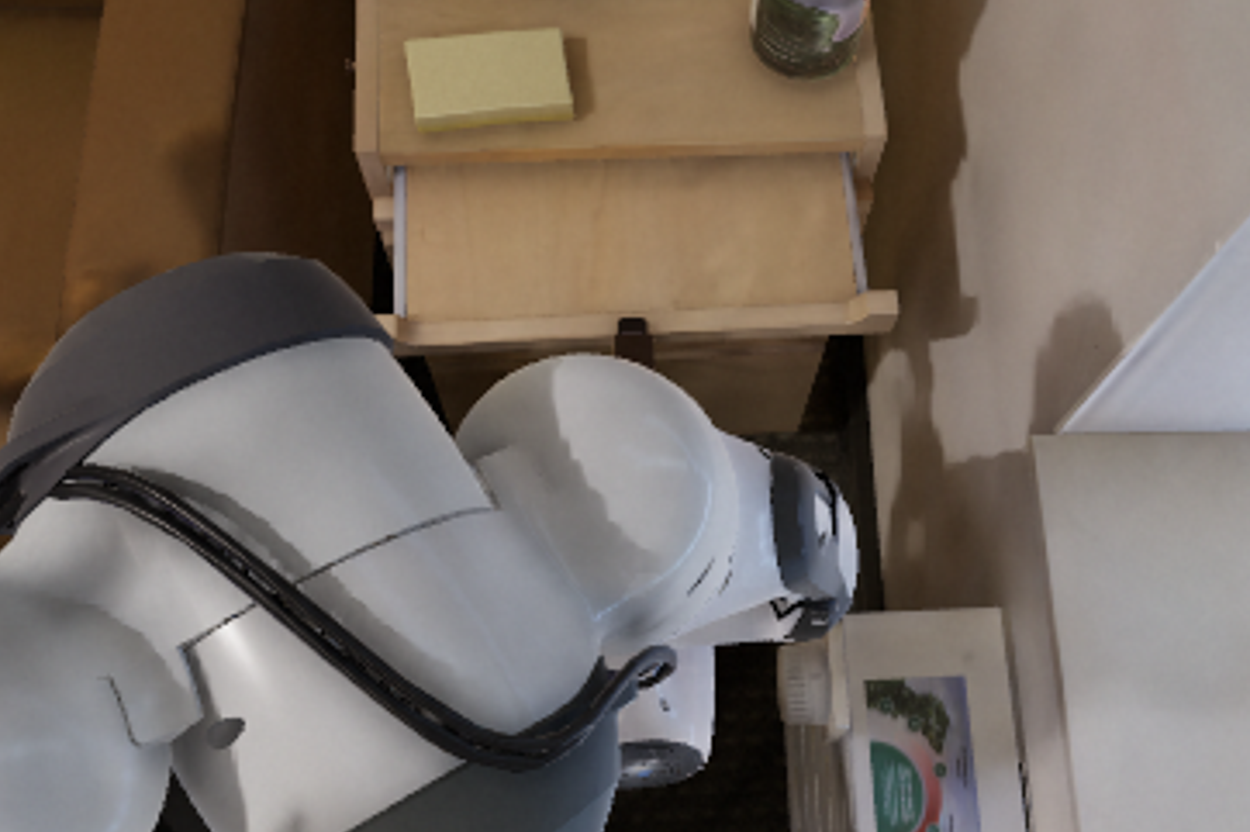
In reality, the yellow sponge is 6.9 centimetres wide.
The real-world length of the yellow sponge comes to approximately 11.0 centimetres.
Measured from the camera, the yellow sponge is 106.1 centimetres away.
